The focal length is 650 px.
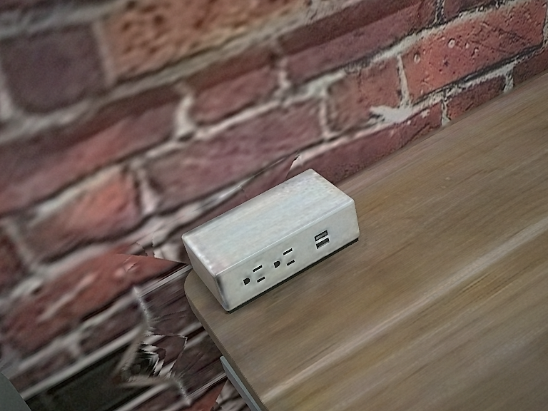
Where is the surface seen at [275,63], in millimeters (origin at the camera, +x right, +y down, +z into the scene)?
(2, -125, 572)

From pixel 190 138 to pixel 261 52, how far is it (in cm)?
9.6

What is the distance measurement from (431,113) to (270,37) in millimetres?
228

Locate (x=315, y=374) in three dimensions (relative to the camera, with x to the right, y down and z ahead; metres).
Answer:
(0.031, 0.126, 0.486)

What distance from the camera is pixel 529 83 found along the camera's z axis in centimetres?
73.6

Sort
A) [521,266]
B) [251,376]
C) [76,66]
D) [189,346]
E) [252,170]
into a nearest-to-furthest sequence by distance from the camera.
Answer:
[76,66], [251,376], [521,266], [252,170], [189,346]

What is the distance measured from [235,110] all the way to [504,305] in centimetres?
27.4

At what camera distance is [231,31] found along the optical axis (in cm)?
52.2

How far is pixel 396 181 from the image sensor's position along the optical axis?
645 mm

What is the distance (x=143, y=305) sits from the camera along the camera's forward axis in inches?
23.67

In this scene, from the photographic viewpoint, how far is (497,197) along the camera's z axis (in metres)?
0.599

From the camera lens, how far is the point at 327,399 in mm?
466

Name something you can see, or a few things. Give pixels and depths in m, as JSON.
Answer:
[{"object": "white power strip", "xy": [274, 229], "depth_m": 0.551}]

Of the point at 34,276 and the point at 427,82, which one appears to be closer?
the point at 34,276

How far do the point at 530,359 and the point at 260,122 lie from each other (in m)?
0.294

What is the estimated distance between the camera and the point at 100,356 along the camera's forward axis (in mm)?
601

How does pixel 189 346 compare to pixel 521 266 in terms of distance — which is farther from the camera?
pixel 189 346

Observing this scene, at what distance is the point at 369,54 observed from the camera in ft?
2.033
